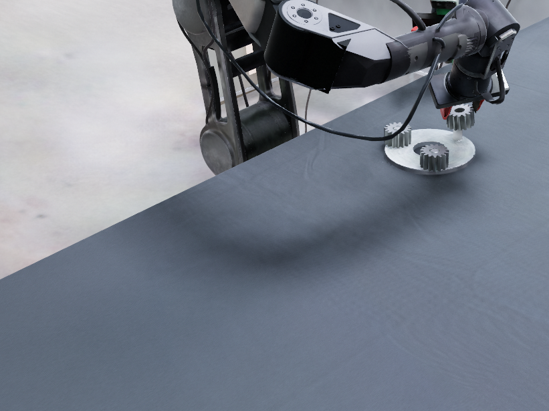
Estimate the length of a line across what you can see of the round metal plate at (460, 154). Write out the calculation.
Real span ~ 13.7 cm
Opposite edges: (384, 152), (475, 152)
Span in pixels = 475 - 384 = 91 px
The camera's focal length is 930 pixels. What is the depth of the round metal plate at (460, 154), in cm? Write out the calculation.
Distance from the camera = focal length * real span / span in pixels = 930 * 13.7 / 91 = 140.0 cm
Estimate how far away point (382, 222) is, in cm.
129.5
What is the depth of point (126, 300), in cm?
119.5
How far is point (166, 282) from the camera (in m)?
1.221
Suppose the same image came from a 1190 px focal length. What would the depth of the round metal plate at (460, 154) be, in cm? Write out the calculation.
Distance from the camera = focal length * real span / span in pixels = 1190 * 13.7 / 91 = 179.2 cm
